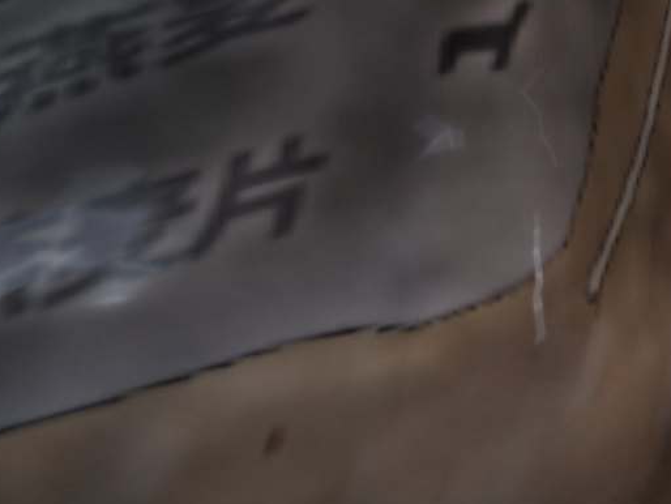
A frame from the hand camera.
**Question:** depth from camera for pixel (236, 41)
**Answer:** The camera depth at pixel (236, 41) is 0.070 meters.

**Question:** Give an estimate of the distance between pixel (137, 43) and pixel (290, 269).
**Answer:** The direct distance between pixel (137, 43) and pixel (290, 269) works out to 0.015 meters.

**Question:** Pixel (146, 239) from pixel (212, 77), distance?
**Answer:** Taking depth into account, pixel (146, 239) and pixel (212, 77) are 0.010 meters apart.

